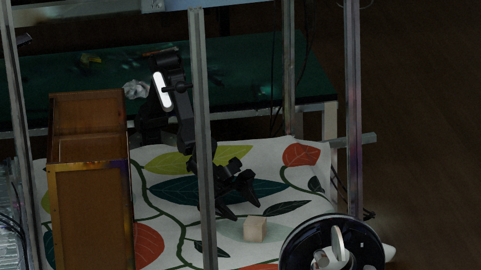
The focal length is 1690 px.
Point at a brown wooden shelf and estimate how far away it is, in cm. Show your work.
Pixel: (81, 141)
Opposite edges: (49, 199), (132, 194)
Apparent size = √((132 - 49)² + (199 - 194)²) = 83 px
Physical size ≈ 19.7 cm
Depth = focal length · physical size / apparent size = 1690 · 19.7 / 83 = 401.1 cm
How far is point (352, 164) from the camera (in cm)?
398.1
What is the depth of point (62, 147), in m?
4.299
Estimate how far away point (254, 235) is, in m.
4.340
